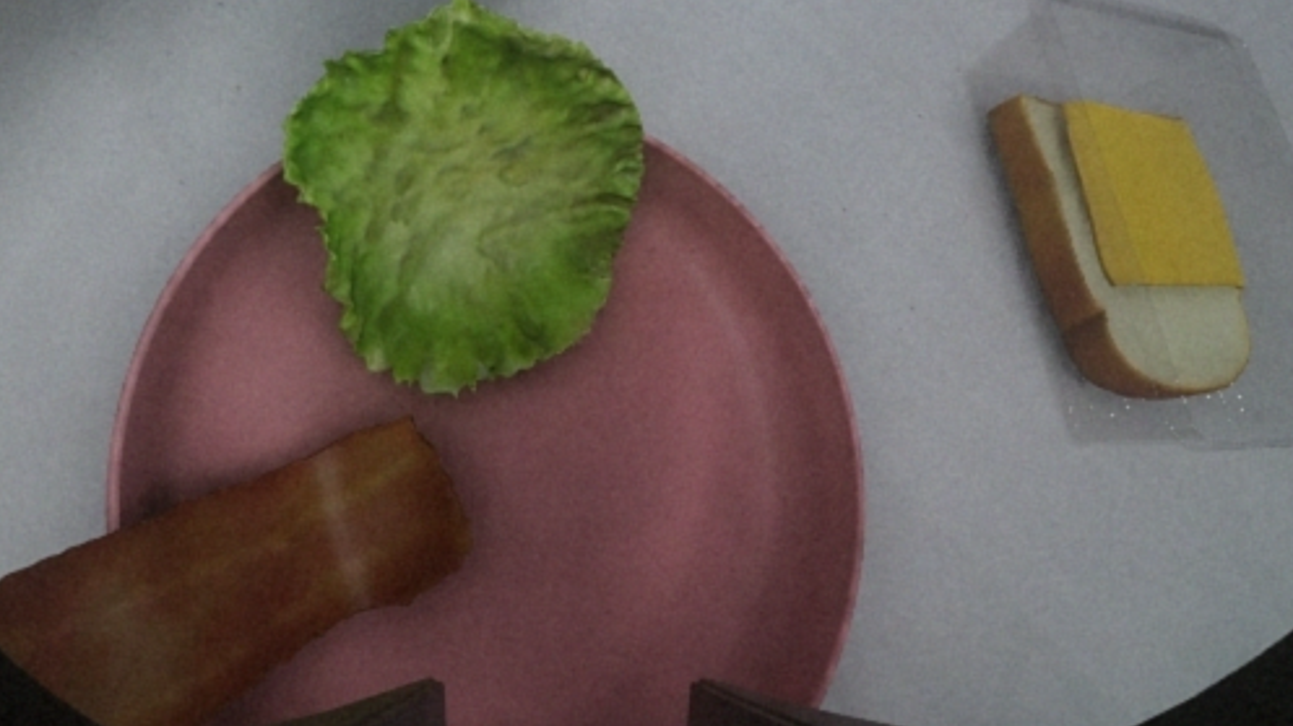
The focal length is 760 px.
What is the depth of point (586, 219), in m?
0.25
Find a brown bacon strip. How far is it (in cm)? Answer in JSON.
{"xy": [152, 667], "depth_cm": 15.2}
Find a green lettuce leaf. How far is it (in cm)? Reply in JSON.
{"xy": [448, 279], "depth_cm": 23.2}
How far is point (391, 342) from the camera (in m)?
0.22
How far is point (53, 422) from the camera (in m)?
0.20
